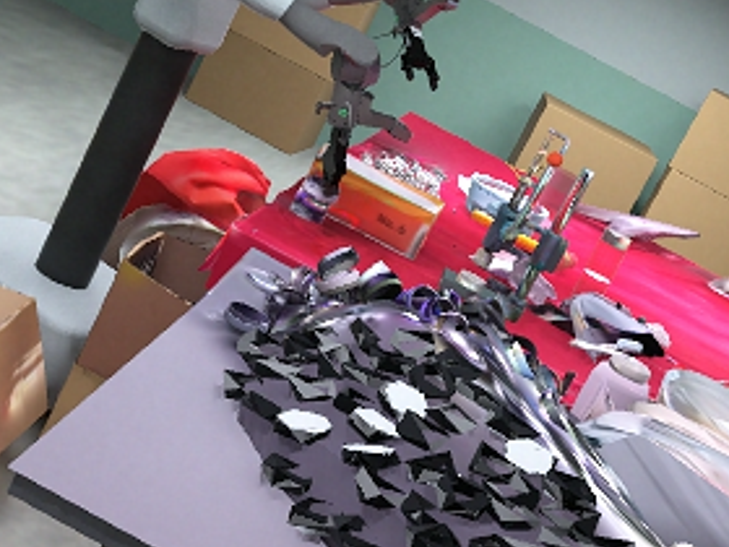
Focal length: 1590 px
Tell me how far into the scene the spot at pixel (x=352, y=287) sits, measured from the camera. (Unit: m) approx. 2.63 meters
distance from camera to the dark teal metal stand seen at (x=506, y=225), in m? approx. 3.22 meters
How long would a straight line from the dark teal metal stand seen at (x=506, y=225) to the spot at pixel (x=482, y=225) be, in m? approx. 0.88 meters
